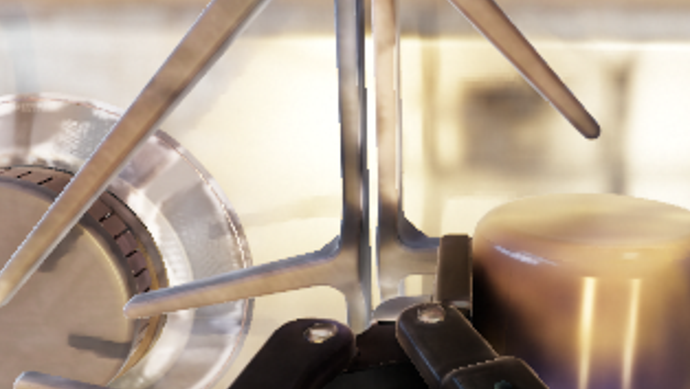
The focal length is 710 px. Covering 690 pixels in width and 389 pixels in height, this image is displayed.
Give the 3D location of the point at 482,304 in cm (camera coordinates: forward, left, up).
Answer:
(14.7, -2.9, -2.3)

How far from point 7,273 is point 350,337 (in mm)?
148

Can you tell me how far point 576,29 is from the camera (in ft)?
0.827

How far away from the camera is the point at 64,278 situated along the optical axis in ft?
0.864

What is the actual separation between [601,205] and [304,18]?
146 mm

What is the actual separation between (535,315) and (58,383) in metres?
0.169

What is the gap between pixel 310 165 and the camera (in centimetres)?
28.3

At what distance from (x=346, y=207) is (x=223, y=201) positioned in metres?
0.089

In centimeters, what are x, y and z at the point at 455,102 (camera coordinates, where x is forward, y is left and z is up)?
(26.8, -4.3, 3.5)

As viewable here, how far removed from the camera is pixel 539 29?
0.254 metres

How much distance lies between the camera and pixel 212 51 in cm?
20.2

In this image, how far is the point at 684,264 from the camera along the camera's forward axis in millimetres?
127

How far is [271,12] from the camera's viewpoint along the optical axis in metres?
0.267

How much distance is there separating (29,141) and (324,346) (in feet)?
0.682

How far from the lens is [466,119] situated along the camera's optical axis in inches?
10.57

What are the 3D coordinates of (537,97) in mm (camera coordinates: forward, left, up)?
(262, -73, 37)

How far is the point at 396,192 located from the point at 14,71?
0.535ft

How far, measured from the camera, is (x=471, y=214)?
10.93 inches
